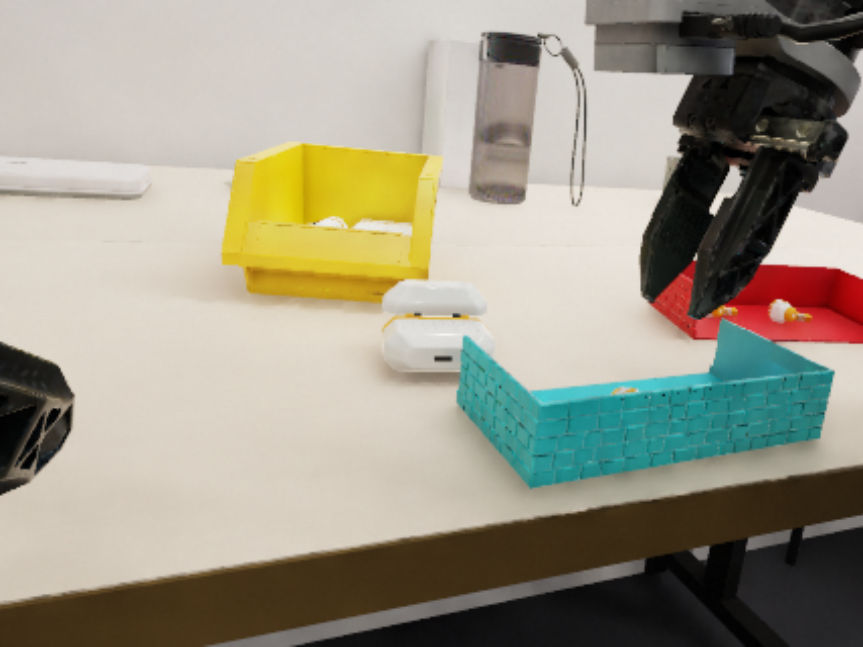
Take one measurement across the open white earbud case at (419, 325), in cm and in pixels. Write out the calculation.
True span ≈ 5.0 cm
Edge pixels: (384, 325), (484, 325)
Span in the image = 484 − 384 = 100 px
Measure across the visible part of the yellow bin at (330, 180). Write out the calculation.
True span ≈ 12.0 cm
Edge pixels: (226, 213), (432, 233)
Span in the image = √((432 − 226)² + (233 − 213)²) = 207 px
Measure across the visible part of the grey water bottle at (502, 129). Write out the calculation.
True span ≈ 15.8 cm
Edge pixels: (495, 203), (509, 64)
Span in the image = √((509 − 495)² + (203 − 64)²) = 140 px
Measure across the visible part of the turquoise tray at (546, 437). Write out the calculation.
True span ≈ 15.7 cm
Edge pixels: (467, 414), (830, 389)
Span in the image = √((830 − 467)² + (414 − 389)²) = 364 px
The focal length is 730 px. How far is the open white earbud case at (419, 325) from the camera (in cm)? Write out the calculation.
Depth = focal length × true span / span in the image = 730 × 5.0 / 100 = 36.5 cm
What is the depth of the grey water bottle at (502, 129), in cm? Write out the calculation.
Depth = focal length × true span / span in the image = 730 × 15.8 / 140 = 82.4 cm
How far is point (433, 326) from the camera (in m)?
0.358
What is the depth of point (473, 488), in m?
0.261
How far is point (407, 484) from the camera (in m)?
0.259
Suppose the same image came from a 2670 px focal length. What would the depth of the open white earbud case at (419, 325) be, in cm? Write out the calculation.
Depth = focal length × true span / span in the image = 2670 × 5.0 / 100 = 133.5 cm
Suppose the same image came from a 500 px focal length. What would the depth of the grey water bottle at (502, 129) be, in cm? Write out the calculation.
Depth = focal length × true span / span in the image = 500 × 15.8 / 140 = 56.4 cm
